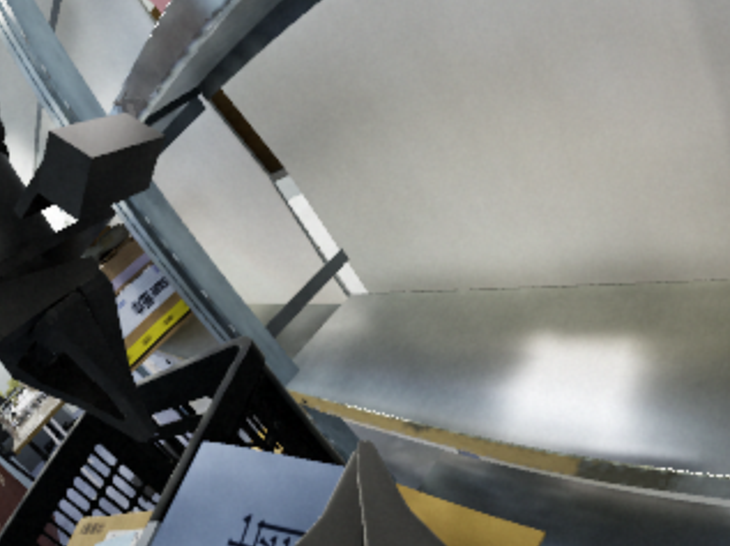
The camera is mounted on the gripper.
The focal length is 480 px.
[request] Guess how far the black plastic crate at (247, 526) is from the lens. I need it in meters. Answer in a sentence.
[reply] The estimated depth of the black plastic crate at (247, 526) from the camera is 0.274 meters.
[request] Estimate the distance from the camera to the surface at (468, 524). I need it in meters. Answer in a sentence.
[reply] The range from the camera to the surface at (468, 524) is 0.439 meters.
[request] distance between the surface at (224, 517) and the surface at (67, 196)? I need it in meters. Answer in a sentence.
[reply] Between the surface at (224, 517) and the surface at (67, 196), the distance is 0.231 meters.
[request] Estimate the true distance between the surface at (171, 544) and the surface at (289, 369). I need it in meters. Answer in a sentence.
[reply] The direct distance between the surface at (171, 544) and the surface at (289, 369) works out to 0.395 meters.
